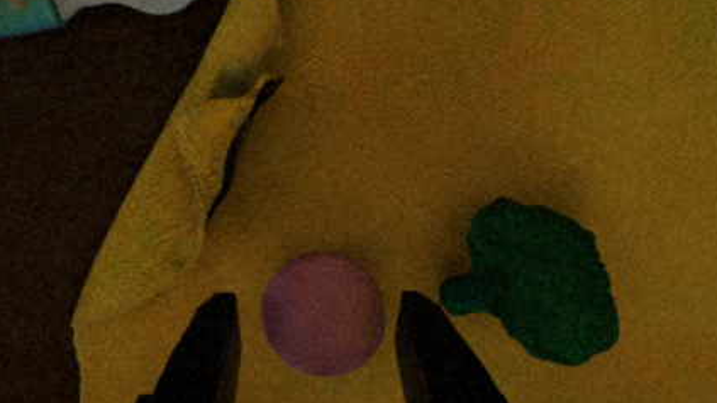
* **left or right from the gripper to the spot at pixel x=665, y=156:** Right.
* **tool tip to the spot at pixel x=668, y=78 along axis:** 2.1 cm.
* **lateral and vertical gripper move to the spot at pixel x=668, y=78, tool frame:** Right by 11.2 cm, up by 7.8 cm.
